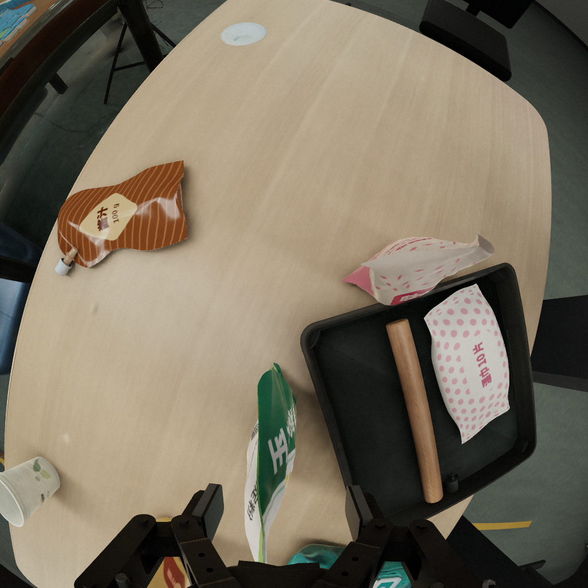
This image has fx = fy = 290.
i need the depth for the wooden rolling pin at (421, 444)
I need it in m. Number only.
0.277

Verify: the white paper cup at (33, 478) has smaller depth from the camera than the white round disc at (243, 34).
Yes.

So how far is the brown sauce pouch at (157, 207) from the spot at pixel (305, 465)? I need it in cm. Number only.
33.0

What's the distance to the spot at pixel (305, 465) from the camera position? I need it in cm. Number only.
29.3

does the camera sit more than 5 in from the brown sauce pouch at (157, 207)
Yes.

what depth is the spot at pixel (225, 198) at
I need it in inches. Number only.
12.4

